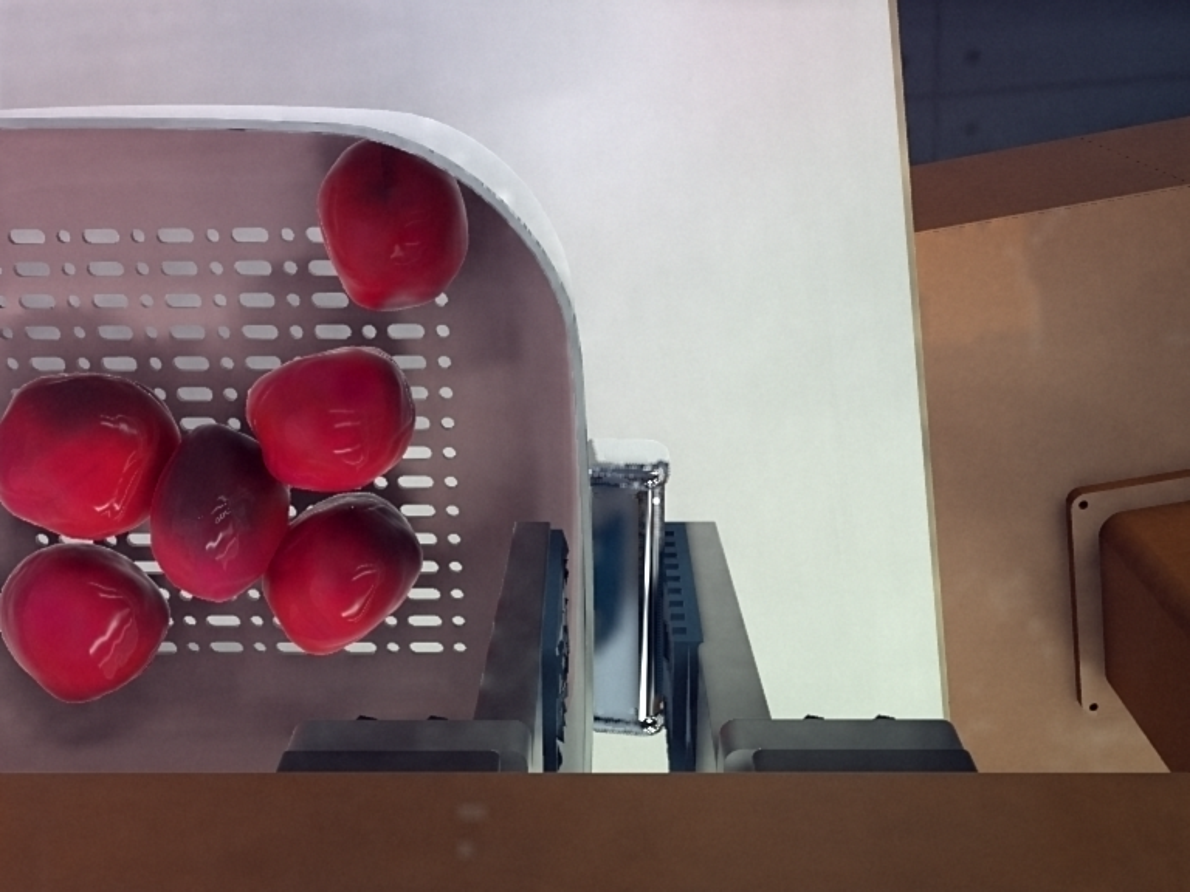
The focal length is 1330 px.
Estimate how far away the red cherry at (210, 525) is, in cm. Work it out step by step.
Physical size ≈ 3.1 cm
Edge pixels: (179, 589), (254, 439)
Size in pixels = √((254 − 179)² + (589 − 439)²) = 168 px
Depth = focal length × physical size / size in pixels = 1330 × 3.1 / 168 = 24.5 cm
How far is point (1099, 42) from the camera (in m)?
1.046
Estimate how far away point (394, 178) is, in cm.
22.1
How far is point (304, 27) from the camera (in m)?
0.295
